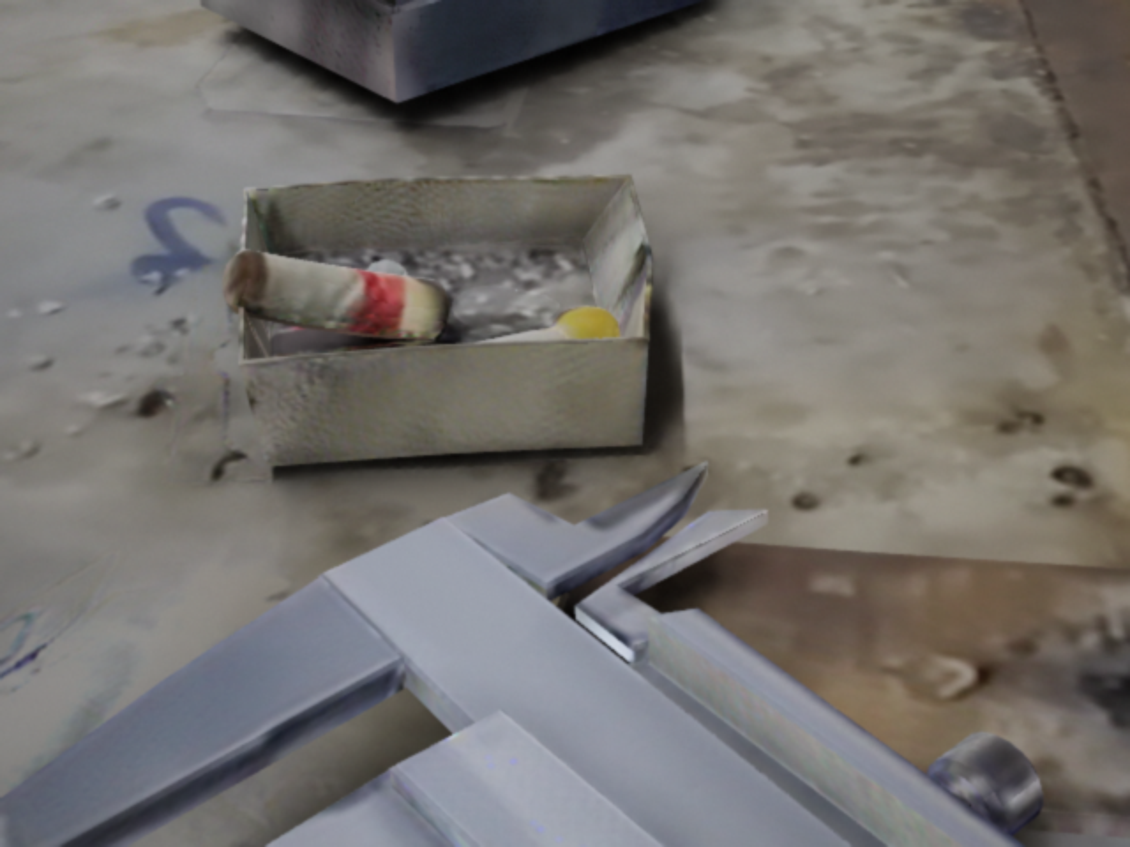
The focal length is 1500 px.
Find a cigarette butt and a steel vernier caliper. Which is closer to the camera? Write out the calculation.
Cigarette butt: pixel (415, 309), depth: about 19.3 cm
Steel vernier caliper: pixel (248, 697), depth: about 11.8 cm
Depths: 11.8 < 19.3
Closer: steel vernier caliper
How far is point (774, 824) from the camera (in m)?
0.105
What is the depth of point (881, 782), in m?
0.105
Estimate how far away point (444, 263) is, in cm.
21.4
